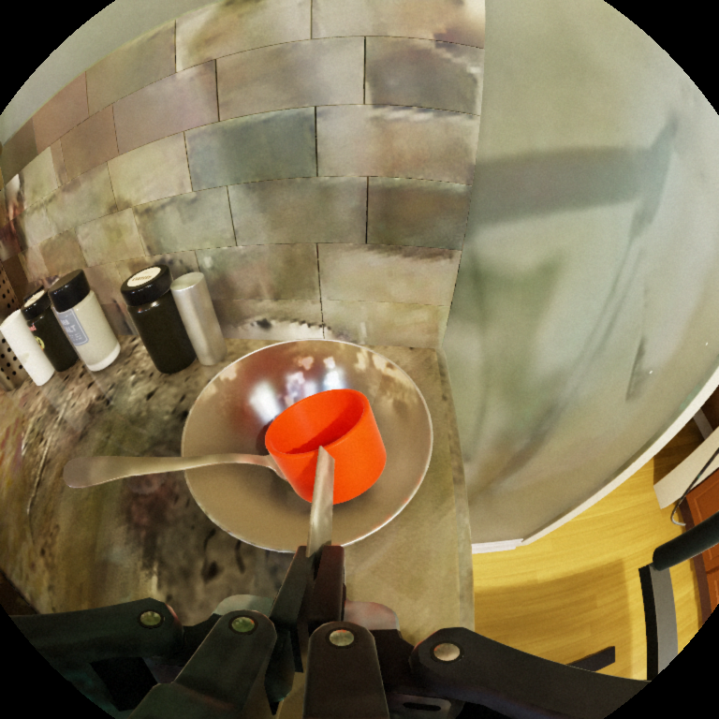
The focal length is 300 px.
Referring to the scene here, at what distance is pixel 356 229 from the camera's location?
0.643 ft

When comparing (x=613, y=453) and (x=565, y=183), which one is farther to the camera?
(x=613, y=453)

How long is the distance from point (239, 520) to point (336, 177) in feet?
0.68

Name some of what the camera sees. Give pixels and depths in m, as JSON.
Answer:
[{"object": "steel grinder", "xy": [198, 321], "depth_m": 0.213}, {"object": "red measuring cup", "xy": [320, 453], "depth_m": 0.105}, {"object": "metal spoon", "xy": [73, 475], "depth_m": 0.079}, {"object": "dark spice shaker", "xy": [45, 325], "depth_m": 0.195}, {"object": "white shaker", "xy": [24, 344], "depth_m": 0.182}]

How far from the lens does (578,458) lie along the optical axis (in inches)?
16.39

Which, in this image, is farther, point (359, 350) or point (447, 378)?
point (447, 378)

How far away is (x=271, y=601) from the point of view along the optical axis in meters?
0.05

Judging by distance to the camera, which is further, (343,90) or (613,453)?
(613,453)

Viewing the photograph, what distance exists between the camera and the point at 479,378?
300 mm

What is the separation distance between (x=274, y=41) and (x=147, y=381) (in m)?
0.29

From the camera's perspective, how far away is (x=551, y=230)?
185 millimetres

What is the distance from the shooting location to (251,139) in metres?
0.15

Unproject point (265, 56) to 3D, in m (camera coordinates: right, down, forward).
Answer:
(-0.059, -0.189, 0.111)

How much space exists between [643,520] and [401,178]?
1.69 m

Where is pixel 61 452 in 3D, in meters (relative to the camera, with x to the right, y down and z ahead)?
(-0.264, 0.082, 0.161)

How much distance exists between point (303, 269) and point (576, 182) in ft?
0.73

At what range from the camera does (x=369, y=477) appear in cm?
12.5

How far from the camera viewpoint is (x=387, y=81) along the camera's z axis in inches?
4.89
